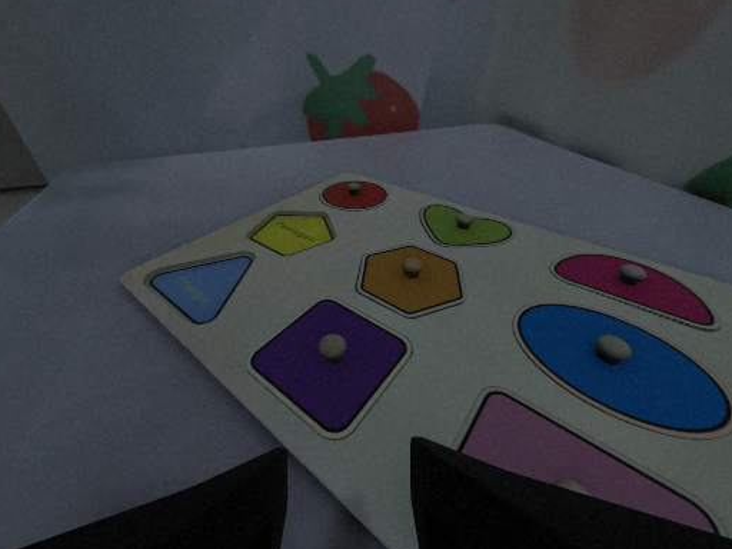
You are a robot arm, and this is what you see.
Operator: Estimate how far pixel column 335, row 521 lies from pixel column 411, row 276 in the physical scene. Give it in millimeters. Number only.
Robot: 128
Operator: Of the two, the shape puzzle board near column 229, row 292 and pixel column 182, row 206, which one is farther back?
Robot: pixel column 182, row 206
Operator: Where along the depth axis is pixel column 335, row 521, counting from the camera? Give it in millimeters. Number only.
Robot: 110
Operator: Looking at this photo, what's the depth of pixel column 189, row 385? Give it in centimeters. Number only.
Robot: 15
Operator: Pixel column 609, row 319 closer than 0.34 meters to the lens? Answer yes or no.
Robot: yes
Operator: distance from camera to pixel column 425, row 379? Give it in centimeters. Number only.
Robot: 15
